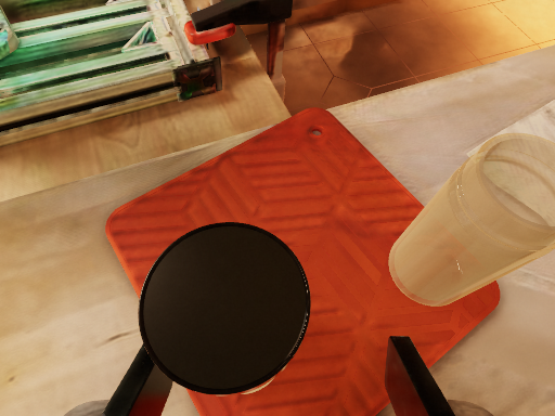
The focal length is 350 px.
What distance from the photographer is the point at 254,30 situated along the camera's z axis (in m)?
1.733

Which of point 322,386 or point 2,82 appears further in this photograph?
point 2,82

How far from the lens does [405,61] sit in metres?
1.688

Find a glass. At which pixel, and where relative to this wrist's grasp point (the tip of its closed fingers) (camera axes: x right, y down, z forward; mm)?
[485, 206], offset (76, -52, -6)

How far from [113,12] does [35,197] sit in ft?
0.739

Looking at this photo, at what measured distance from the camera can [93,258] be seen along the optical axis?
22.1 centimetres

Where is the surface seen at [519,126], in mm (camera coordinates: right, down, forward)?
(194, -66, 284)

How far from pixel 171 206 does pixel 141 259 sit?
4.0 centimetres

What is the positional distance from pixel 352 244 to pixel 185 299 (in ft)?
0.474

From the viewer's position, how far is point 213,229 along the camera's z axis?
0.378 ft

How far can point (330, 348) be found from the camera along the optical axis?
19.7 centimetres

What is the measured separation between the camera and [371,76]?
64.16 inches

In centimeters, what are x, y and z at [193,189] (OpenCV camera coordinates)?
(-5.8, -1.3, 24.2)

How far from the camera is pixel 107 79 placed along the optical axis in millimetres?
314

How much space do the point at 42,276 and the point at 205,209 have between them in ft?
0.344

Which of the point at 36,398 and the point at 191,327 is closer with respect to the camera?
the point at 191,327

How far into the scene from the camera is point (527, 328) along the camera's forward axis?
0.210 m

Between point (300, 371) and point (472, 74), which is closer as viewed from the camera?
point (300, 371)
